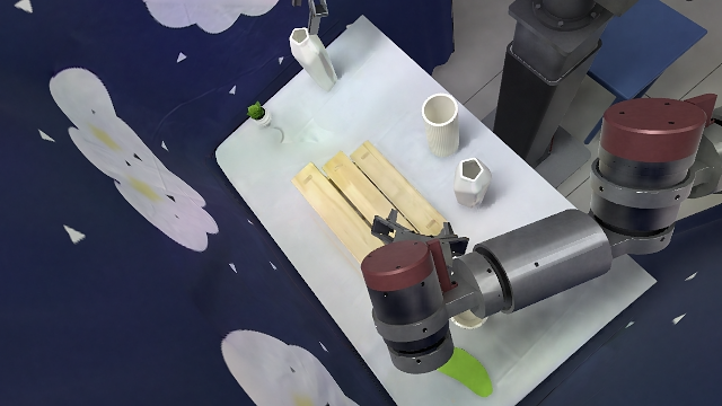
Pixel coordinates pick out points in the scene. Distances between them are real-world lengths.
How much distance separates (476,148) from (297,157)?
0.490 metres

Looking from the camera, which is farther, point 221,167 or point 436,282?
point 221,167

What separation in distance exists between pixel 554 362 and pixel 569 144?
105.5 cm

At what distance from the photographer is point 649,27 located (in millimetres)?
1255

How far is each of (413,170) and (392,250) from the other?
0.682 metres

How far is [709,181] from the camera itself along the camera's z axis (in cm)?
36.7

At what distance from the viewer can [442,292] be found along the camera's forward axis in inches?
14.76

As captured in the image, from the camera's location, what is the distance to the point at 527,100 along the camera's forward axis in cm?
107.7

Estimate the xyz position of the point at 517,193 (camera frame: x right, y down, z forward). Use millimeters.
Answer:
(376, -23, 955)

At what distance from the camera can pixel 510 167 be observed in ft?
3.193

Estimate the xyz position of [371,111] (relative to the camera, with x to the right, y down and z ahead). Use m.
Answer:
(0.030, -0.256, 1.104)

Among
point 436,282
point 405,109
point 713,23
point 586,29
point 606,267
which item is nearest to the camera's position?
point 436,282

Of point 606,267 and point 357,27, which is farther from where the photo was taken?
point 357,27

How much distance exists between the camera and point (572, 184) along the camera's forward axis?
1.626 metres

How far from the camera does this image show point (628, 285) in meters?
0.852

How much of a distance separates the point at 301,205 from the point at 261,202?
0.125 meters

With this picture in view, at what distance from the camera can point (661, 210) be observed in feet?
1.180

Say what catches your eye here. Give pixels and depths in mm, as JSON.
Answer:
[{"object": "white cylindrical vase", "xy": [445, 144], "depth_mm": 933}, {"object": "white faceted vase", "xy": [473, 186], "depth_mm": 786}]
